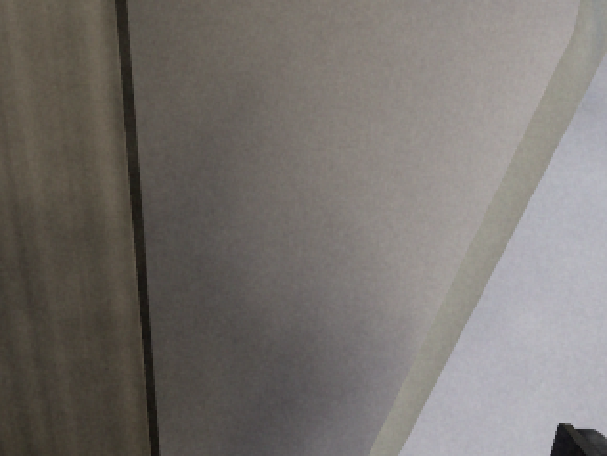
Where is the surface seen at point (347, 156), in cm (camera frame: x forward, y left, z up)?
(9.9, -0.4, 0.7)

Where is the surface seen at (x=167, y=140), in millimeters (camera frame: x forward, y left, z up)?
(63, 8, 5)

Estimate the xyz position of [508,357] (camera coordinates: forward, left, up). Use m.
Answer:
(0.527, -0.102, -0.065)

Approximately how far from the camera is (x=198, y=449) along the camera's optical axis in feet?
0.268

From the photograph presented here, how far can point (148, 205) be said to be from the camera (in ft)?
0.207

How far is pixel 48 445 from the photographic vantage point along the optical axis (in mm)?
80

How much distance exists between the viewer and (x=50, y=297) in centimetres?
7.1

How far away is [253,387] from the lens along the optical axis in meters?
0.091

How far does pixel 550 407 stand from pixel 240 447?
443 millimetres

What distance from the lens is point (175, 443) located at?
0.252 ft

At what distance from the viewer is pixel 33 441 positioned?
0.081m

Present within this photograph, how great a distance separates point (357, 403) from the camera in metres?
0.131

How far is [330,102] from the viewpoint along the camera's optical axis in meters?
0.090
